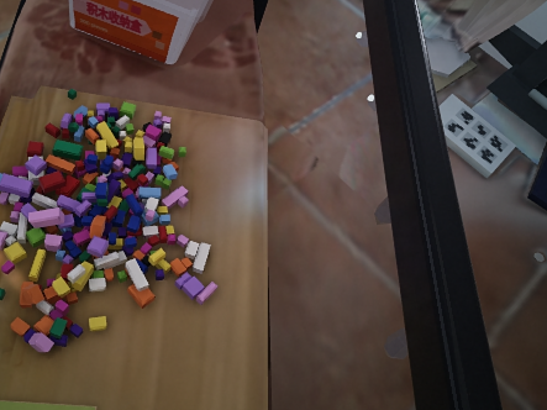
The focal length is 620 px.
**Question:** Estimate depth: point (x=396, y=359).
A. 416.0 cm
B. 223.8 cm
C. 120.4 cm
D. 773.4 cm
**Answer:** C.

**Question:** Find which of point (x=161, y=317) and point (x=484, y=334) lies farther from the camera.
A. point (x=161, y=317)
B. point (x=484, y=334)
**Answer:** A.

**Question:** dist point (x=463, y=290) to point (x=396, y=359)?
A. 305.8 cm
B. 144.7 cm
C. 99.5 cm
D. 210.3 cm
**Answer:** C.

